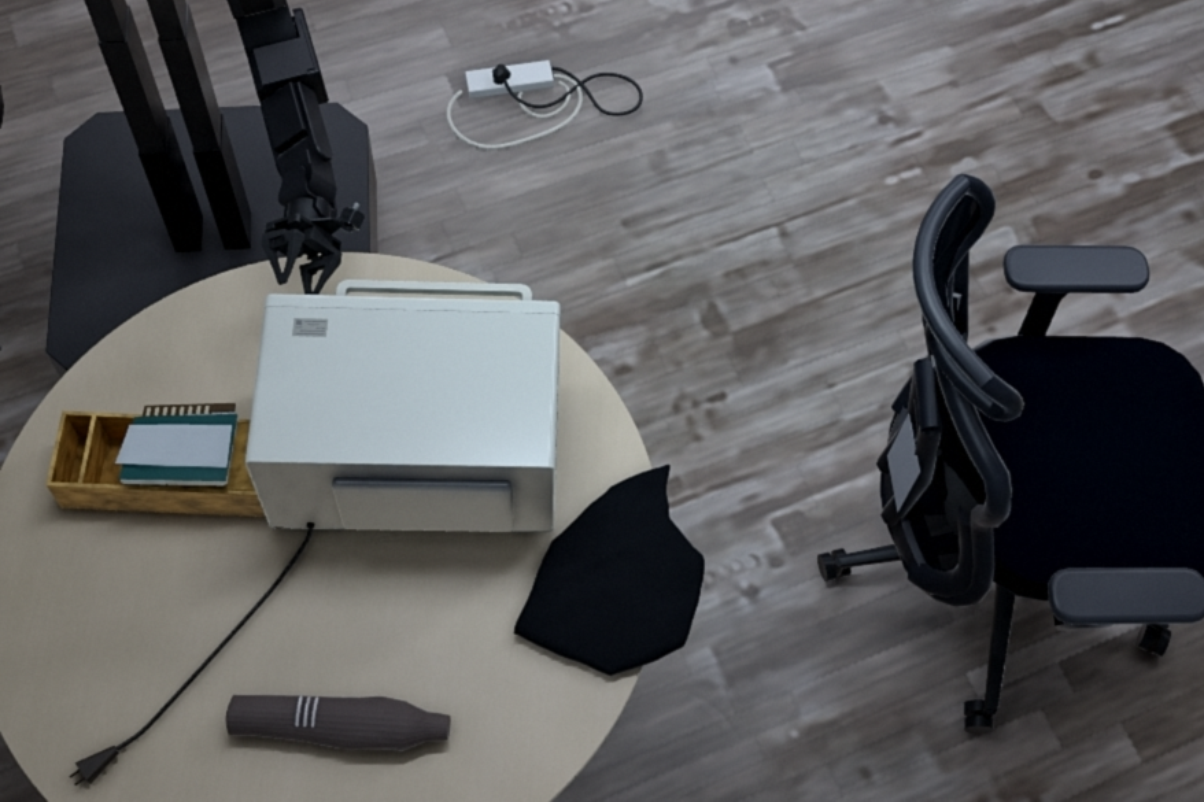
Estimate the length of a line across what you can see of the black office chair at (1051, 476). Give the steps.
Physical span ≈ 96.5 cm
Edges: (972, 733), (1123, 245)
Span in the image = √((1123 - 972)² + (733 - 245)²) = 511 px
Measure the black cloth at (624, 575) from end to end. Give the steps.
Physical span ≈ 33.4 cm
Edges: (587, 665), (670, 467)
Span in the image = √((670 - 587)² + (665 - 467)²) = 215 px
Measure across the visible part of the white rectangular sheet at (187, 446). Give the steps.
Physical span ≈ 15.2 cm
Edges: (122, 446), (229, 446)
Span in the image = 229 - 122 = 107 px
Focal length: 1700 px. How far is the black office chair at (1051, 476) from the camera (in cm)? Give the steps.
Depth = focal length × physical span / span in the image = 1700 × 96.5 / 511 = 321.0 cm
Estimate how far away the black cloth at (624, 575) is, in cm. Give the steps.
Depth = focal length × physical span / span in the image = 1700 × 33.4 / 215 = 264.1 cm
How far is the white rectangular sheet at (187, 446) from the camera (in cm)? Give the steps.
Depth = focal length × physical span / span in the image = 1700 × 15.2 / 107 = 241.5 cm
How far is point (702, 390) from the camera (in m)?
3.546
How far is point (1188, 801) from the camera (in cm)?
320.9
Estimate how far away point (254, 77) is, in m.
2.666
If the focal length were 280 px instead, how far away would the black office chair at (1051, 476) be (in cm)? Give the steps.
Depth = focal length × physical span / span in the image = 280 × 96.5 / 511 = 52.9 cm
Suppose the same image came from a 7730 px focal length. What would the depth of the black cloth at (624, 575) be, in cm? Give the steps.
Depth = focal length × physical span / span in the image = 7730 × 33.4 / 215 = 1200.8 cm
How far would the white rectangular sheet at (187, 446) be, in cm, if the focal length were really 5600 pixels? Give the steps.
Depth = focal length × physical span / span in the image = 5600 × 15.2 / 107 = 795.5 cm
